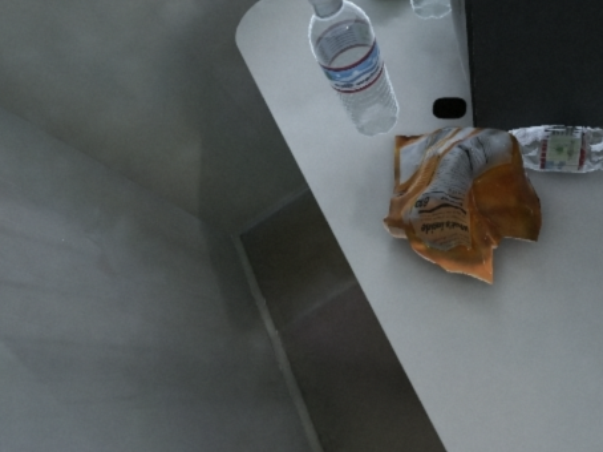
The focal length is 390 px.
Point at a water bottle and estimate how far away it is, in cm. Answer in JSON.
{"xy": [353, 33], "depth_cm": 35.5}
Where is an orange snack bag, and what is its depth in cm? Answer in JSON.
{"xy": [446, 177], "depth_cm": 35.5}
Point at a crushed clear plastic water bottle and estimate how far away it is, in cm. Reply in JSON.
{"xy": [583, 145], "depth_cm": 36.3}
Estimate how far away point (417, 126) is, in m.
0.482
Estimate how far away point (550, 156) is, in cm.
37.6
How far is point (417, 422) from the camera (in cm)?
97.9
